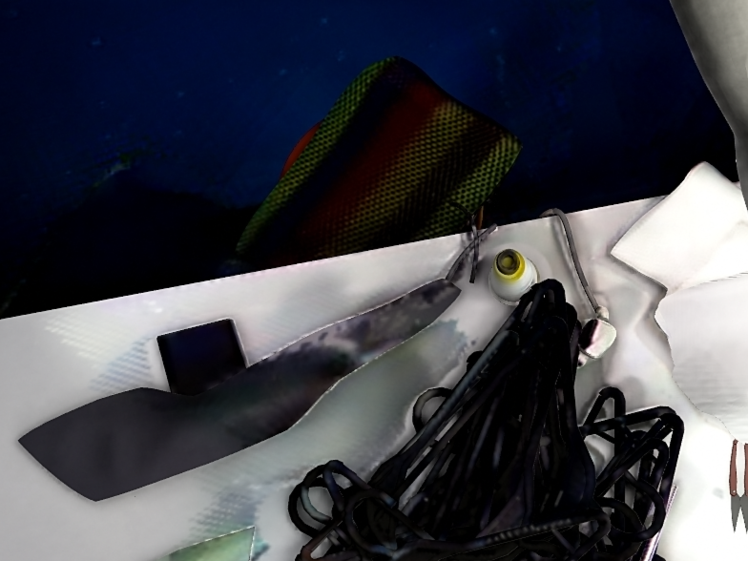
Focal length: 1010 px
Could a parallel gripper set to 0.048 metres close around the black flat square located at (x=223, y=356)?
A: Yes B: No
B: No
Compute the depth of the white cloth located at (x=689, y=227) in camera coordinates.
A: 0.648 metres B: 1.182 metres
B: 1.182 metres
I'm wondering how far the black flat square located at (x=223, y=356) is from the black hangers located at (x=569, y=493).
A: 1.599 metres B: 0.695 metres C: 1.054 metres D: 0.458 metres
D: 0.458 metres
